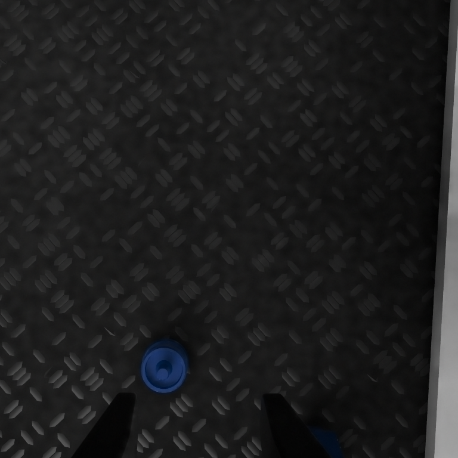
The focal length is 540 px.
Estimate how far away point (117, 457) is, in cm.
9.6
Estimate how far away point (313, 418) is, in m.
0.172
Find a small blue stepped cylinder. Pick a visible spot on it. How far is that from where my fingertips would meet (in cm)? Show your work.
Where the fingertips would meet: pixel (198, 410), depth ≈ 12.0 cm
Small blue stepped cylinder: pixel (170, 359), depth ≈ 16.0 cm
Forward = object depth − fingertip depth = 16.0 − 12.0 = 4.0 cm
Right of the fingertips ≈ -0.8 cm
Down from the fingertips ≈ -0.2 cm
Distance = √(forward² + right² + down²) = √(4.0² + (-0.8)² + (-0.2)²) = 4.1 cm
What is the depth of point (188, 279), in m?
0.175
